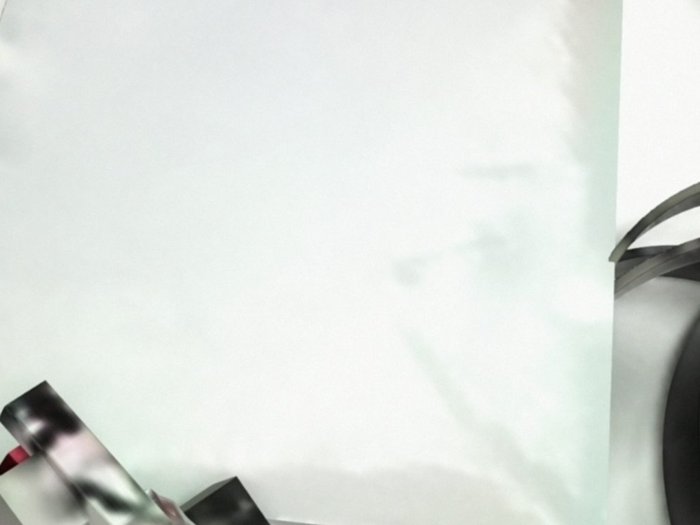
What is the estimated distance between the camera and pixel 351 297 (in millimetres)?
972

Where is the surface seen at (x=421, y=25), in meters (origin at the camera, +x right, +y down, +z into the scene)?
(0.024, -0.078, 1.027)

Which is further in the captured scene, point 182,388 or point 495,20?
point 495,20

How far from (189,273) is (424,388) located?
0.267ft

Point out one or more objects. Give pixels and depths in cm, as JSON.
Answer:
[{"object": "black coiled strip", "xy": [687, 423], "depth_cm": 102.6}]

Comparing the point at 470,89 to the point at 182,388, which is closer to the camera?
the point at 182,388

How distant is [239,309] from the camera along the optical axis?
960 millimetres

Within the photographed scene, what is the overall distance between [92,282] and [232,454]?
69 millimetres

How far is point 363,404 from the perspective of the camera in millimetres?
955

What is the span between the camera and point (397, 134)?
3.297ft

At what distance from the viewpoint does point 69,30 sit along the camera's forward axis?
0.990m

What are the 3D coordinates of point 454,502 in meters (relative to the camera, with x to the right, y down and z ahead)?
(0.032, 0.073, 0.947)

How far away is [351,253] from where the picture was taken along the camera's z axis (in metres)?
0.980

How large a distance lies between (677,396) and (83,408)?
21.9 cm

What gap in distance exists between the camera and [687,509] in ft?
3.341

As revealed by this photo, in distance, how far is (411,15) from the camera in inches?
40.48

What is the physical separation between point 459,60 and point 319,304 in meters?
0.108
